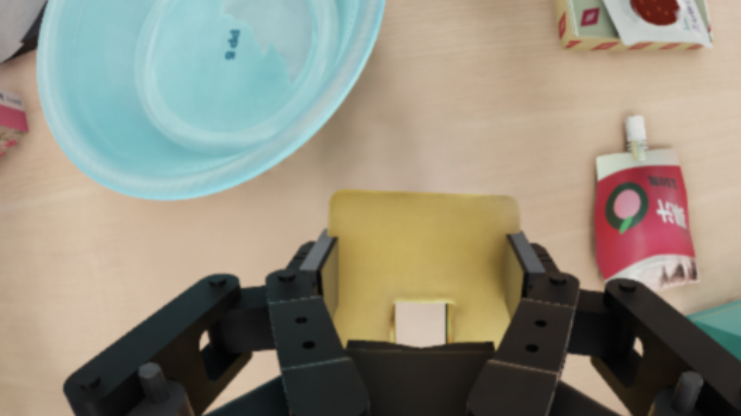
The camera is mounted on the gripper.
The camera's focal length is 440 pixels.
1. How far would the fingers have to move in a straight line to touch the teal box located at (712, 326)?
260mm
2. How far sideways must you move the gripper to be aligned with the red pouch located at (654, 248)?
right: 166mm
3. How far should the end effector advance along its axis to be level with the white snack packet located at (634, 0)?
172mm
4. In order to align with the white snack packet located at (634, 0), should the arm translate left or right?
right
5. How far must I push the gripper forward so the fingertips line up with the red pouch located at (654, 248)?
123mm
